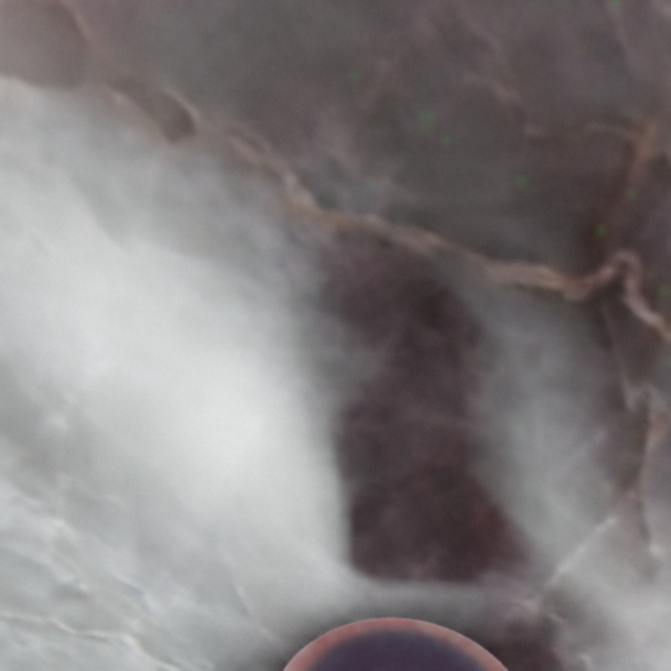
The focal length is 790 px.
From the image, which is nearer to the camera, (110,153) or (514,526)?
(110,153)

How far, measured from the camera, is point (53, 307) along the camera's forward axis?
101mm

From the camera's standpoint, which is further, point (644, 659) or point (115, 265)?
point (644, 659)

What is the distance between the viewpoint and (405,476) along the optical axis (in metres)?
0.111

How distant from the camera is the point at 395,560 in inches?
4.60

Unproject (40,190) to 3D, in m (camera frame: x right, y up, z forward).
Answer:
(-0.035, 0.017, 0.095)

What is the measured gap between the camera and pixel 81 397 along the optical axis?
10.6 centimetres

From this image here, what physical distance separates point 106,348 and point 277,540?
0.037 meters

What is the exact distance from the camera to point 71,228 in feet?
0.318

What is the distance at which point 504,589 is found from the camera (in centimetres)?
11.9

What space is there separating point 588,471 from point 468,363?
2.4cm

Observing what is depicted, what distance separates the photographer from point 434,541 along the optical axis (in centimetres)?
11.5

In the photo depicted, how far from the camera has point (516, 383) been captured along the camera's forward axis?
4.13 inches

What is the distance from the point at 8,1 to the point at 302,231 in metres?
0.041

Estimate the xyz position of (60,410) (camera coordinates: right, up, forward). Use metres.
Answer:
(-0.037, -0.010, 0.107)

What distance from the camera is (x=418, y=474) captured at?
0.363 ft

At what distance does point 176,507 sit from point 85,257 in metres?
0.038

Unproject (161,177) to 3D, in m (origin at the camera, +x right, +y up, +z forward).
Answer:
(-0.021, 0.019, 0.094)

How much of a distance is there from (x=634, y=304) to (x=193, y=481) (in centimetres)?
6.4

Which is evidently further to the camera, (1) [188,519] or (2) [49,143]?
(1) [188,519]

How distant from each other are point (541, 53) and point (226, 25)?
0.115 ft
